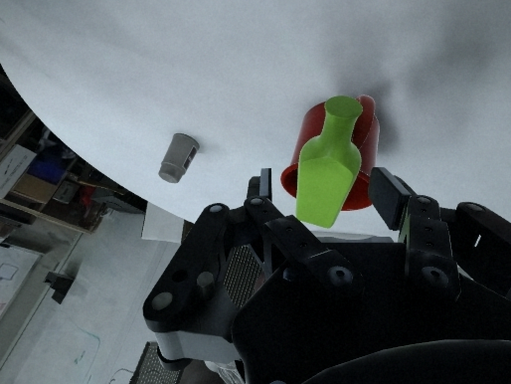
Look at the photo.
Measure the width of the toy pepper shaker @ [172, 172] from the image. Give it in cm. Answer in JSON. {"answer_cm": 3.7}
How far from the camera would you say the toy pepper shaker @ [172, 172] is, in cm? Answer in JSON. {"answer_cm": 36.7}
